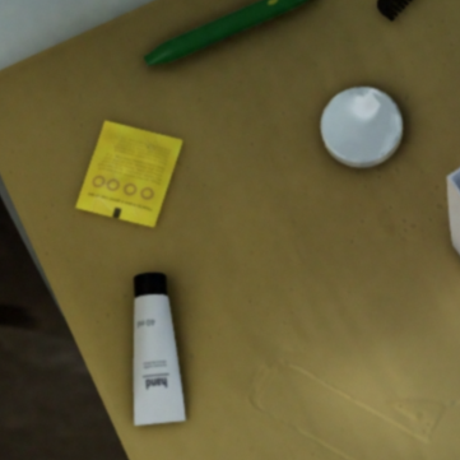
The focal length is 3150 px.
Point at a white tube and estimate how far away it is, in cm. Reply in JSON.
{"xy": [149, 353], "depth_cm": 240.4}
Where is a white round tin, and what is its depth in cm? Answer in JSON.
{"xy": [358, 114], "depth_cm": 246.8}
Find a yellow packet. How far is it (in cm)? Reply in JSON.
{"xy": [134, 184], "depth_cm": 246.9}
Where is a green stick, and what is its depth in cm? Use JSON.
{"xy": [230, 21], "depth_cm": 250.1}
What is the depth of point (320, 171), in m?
2.470
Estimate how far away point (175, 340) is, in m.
2.427
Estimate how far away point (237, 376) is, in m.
2.415
